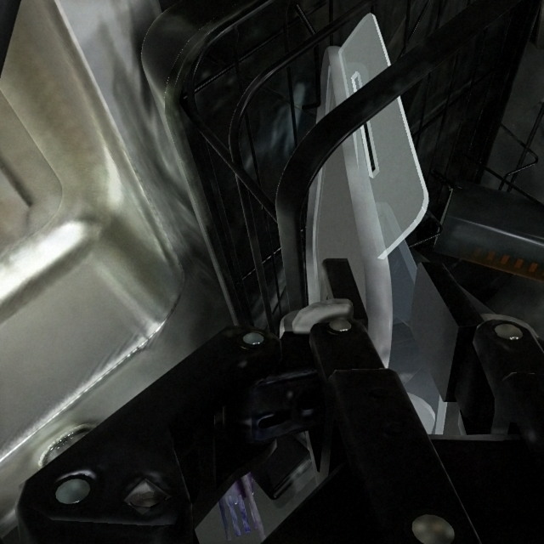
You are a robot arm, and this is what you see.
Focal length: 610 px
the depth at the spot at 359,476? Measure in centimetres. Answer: 8.5
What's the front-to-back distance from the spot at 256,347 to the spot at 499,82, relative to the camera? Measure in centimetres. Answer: 36.6
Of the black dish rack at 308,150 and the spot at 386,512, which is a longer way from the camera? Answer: black dish rack at 308,150
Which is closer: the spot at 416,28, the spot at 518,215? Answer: spot at 416,28
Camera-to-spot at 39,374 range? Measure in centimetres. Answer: 43.9
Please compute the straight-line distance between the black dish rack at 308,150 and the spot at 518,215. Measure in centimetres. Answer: 34.5
